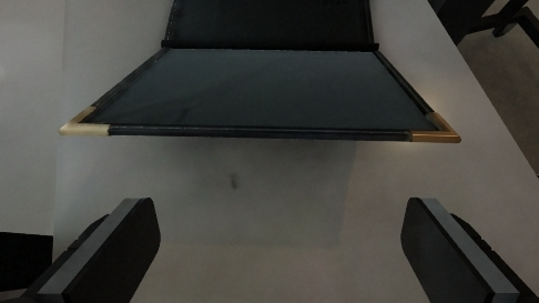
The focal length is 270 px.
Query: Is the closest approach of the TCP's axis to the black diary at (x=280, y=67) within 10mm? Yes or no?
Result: No
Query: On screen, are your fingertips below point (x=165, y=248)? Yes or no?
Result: No
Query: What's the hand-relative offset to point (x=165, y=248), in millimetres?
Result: 91mm left / 97mm down / 81mm forward
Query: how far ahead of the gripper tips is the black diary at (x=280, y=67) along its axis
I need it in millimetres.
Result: About 155mm
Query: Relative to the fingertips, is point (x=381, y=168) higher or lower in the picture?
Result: Higher
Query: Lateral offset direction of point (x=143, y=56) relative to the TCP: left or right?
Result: Left
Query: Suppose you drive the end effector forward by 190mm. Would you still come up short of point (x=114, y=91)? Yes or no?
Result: No
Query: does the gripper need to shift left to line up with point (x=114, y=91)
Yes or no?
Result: Yes
